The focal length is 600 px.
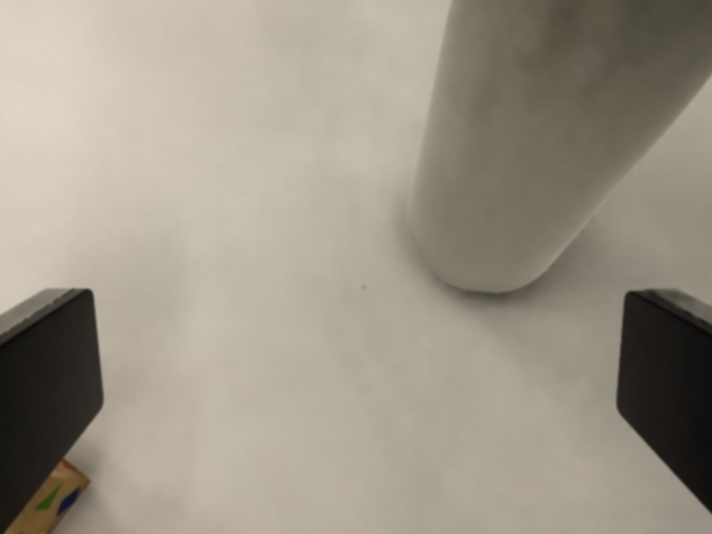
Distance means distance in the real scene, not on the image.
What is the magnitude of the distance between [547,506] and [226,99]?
0.238 meters

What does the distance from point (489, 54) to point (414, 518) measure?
17.4cm

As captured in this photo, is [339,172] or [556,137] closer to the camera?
[556,137]

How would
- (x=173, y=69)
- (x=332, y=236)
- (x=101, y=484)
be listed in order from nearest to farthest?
(x=101, y=484), (x=332, y=236), (x=173, y=69)

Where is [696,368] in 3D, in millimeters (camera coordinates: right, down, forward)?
(44, 13, 80)

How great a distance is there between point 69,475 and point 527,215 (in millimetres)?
186

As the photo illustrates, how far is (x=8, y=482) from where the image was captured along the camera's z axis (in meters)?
0.071

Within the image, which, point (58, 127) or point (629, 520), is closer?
point (629, 520)

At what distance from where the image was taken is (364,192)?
0.287 m

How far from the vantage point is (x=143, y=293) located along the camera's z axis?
0.266 metres

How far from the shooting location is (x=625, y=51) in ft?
0.409

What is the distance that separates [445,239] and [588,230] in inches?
3.57

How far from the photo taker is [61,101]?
0.994ft

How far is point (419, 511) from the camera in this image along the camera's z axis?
23.6 centimetres

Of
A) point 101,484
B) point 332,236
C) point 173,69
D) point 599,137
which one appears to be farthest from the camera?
point 173,69

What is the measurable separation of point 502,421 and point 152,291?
160 mm

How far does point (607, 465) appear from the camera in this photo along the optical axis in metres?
0.244

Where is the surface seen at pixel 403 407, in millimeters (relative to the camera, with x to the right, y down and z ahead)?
(19, 58, 250)

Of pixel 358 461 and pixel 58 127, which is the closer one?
pixel 358 461

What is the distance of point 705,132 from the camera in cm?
30.5

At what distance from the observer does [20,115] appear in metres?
0.299

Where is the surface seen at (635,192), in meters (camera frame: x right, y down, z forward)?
(0.134, -0.036, 0.291)

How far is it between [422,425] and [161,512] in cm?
10.8
